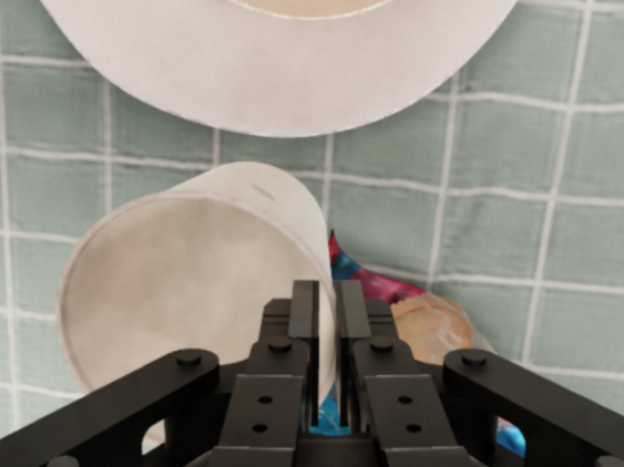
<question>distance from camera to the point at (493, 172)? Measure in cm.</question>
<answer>34.1</answer>
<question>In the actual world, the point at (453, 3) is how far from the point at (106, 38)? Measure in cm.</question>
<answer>13.1</answer>
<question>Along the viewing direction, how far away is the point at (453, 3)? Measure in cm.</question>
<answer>30.6</answer>
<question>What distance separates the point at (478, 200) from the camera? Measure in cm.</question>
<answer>34.5</answer>
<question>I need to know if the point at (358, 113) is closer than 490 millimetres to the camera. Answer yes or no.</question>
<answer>yes</answer>
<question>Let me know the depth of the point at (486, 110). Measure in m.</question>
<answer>0.337</answer>
